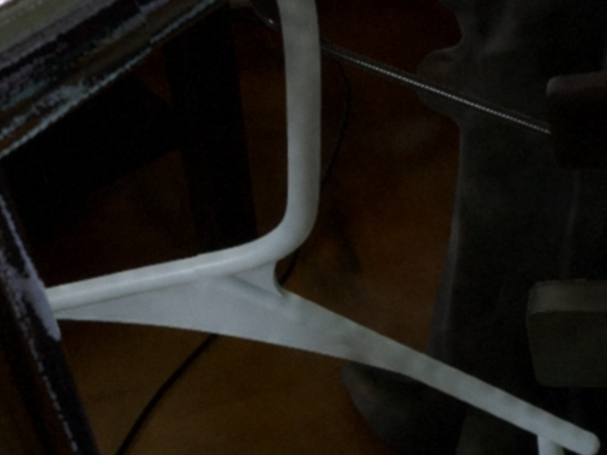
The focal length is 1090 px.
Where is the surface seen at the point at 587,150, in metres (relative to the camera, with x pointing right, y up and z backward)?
(0.064, 0.017, -0.240)

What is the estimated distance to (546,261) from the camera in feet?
2.542

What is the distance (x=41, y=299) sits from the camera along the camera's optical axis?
189 mm

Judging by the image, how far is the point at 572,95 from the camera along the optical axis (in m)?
0.231

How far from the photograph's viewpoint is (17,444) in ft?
0.648

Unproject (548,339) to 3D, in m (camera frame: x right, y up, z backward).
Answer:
(0.044, -0.020, -0.193)

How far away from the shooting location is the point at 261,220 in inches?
54.99

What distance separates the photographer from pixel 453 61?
31.88 inches

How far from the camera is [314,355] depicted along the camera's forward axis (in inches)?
48.56

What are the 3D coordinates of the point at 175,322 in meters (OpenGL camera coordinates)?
(-0.031, -0.024, -0.271)

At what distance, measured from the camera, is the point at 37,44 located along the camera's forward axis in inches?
6.46

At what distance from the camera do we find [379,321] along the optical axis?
49.90 inches
